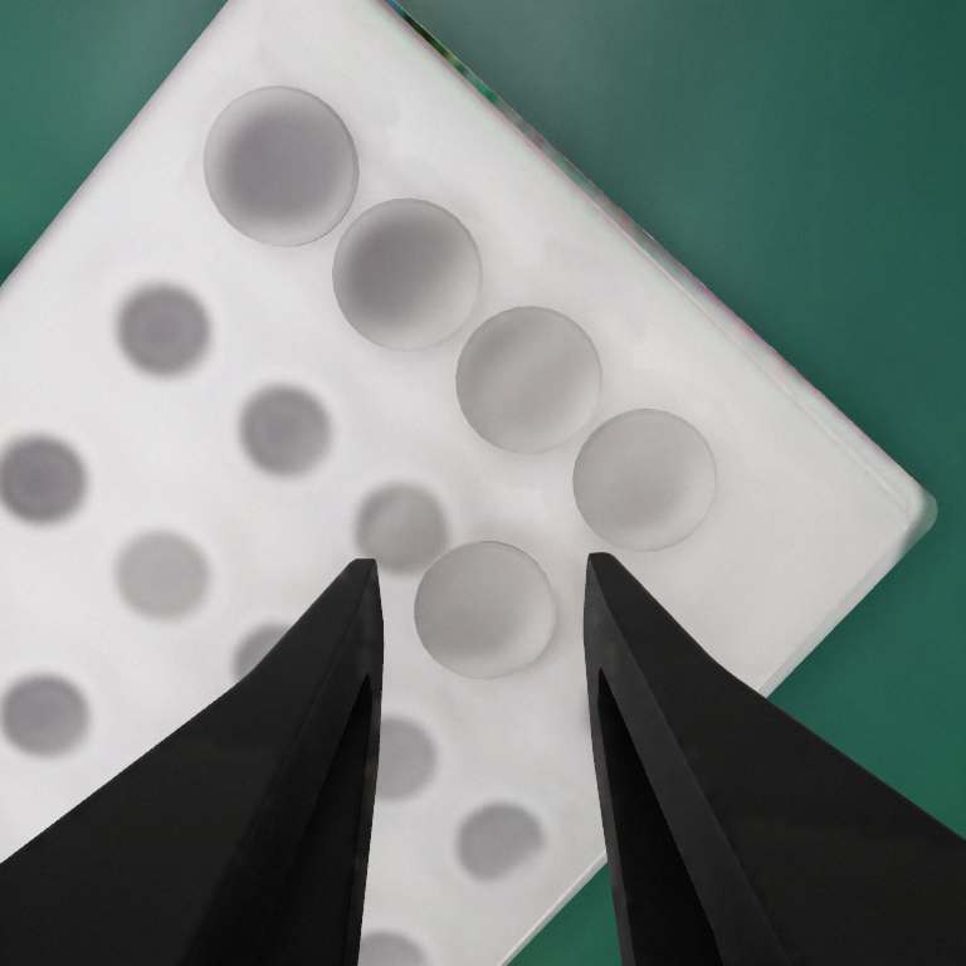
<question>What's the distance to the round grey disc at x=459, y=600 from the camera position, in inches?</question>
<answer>4.9 in</answer>
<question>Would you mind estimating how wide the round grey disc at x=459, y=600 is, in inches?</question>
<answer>0.8 in</answer>
